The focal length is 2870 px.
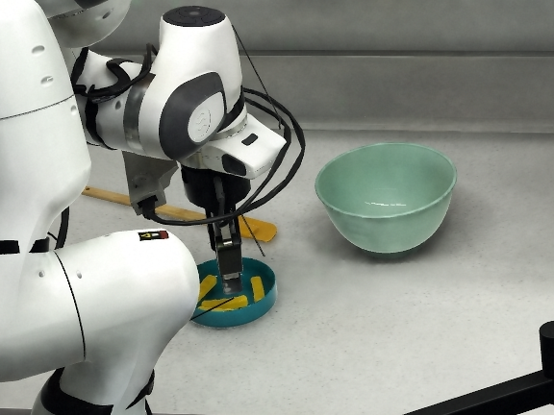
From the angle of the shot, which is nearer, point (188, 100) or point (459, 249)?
point (188, 100)

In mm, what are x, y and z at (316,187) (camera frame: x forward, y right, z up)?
(3353, 47, 23)

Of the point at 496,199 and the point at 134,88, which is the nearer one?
the point at 134,88

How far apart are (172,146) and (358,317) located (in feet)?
1.19

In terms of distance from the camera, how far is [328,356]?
3212mm

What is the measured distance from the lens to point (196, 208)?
351.1 centimetres

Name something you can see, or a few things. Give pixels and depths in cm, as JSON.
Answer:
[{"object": "green bowl", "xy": [391, 212], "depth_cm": 342.8}]

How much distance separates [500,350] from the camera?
318.6cm

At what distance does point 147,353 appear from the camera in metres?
2.71

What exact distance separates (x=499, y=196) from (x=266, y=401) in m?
0.47

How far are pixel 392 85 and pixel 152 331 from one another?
974 millimetres

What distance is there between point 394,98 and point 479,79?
0.11 metres

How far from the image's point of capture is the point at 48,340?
8.719ft

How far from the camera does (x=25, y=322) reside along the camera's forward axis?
2.65 meters

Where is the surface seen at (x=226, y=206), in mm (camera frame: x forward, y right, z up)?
(3190, -56, 2)

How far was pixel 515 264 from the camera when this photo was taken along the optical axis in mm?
3329

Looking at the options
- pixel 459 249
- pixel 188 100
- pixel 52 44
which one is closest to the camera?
pixel 52 44

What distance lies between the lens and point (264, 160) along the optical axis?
10.256 feet
